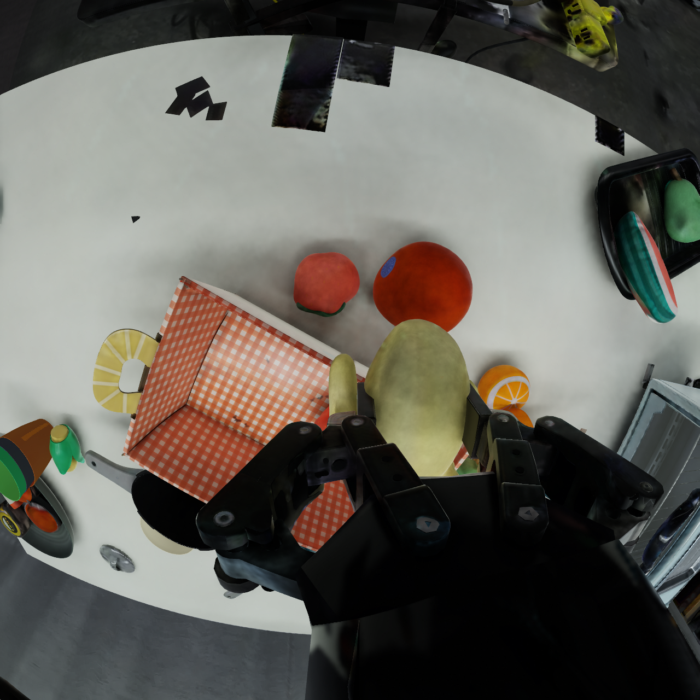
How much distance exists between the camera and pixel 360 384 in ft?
0.534

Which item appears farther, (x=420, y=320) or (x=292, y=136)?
(x=292, y=136)

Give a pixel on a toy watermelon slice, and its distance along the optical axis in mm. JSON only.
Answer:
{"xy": [632, 255], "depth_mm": 274}

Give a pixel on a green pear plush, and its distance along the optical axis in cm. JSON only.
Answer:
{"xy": [687, 230], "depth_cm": 26.7}

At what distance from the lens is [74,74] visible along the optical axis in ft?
0.726

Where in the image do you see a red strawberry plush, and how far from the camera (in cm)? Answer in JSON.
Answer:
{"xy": [316, 296], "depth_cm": 28.1}

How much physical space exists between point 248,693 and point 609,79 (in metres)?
2.467

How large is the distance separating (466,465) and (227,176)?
1.227 ft

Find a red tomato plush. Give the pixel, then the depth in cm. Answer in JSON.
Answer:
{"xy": [442, 283], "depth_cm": 24.6}

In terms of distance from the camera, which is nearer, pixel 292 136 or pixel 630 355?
pixel 292 136

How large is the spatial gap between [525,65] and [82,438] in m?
1.577

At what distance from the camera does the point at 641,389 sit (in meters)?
0.378

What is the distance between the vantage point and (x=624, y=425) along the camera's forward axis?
396 mm

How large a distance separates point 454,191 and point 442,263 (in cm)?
10.0

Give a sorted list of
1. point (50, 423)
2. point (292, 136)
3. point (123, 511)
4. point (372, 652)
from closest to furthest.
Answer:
1. point (372, 652)
2. point (292, 136)
3. point (50, 423)
4. point (123, 511)

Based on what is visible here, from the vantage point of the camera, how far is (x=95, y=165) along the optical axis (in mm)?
265

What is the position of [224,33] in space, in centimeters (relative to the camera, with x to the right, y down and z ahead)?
(-42.3, -106.7, 77.5)

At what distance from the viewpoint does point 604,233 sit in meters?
0.281

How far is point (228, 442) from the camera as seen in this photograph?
33.8cm

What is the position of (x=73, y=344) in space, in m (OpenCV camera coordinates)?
(-0.331, -0.007, 0.326)

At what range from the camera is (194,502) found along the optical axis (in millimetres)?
382
